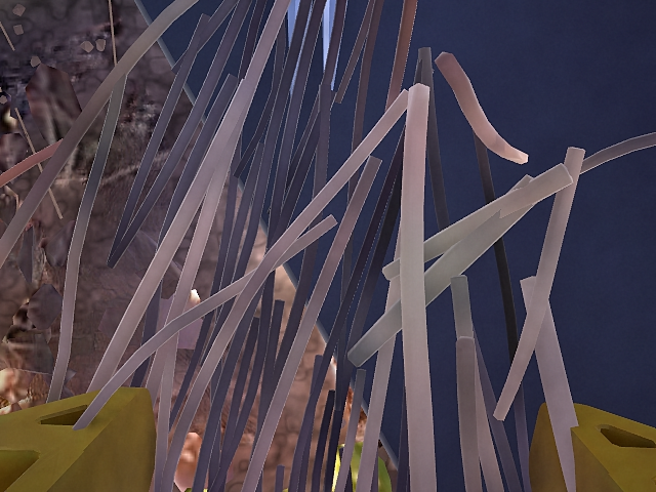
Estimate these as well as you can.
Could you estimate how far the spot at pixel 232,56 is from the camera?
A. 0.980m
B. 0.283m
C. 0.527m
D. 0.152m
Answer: D
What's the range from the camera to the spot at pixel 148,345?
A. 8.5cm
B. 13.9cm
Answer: A
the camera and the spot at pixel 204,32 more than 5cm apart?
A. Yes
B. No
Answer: A
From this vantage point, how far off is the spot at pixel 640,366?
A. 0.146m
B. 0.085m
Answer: A
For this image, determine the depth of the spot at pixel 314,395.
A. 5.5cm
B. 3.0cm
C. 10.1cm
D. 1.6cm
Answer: C
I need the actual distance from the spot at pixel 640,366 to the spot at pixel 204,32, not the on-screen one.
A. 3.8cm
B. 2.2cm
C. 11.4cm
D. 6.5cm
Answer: C
